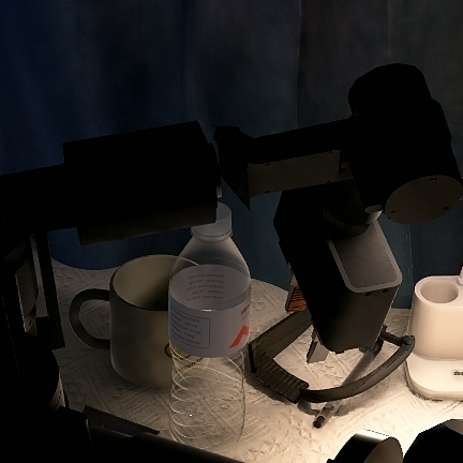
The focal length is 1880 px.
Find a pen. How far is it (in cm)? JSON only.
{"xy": [364, 359], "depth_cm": 168.4}
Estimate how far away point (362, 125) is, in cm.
129.6
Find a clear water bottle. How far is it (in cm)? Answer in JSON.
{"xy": [207, 332], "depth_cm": 149.3}
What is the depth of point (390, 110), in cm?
129.0
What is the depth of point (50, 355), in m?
1.035
